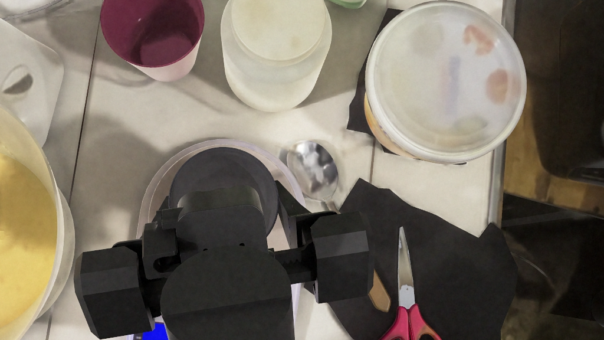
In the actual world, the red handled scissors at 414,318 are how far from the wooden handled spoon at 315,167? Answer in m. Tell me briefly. Roughly 0.180 m.
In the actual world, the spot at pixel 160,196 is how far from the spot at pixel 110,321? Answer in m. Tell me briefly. Roughly 0.225 m.
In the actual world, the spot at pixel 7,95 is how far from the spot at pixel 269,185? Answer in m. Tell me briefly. Roughly 0.269 m.
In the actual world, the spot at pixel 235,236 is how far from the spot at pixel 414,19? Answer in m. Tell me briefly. Roughly 0.311 m.
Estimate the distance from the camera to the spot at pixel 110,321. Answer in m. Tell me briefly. It's roughly 0.406 m from the lens.
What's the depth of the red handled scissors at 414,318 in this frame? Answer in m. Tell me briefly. 0.641 m from the camera.
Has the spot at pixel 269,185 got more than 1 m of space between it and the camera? No
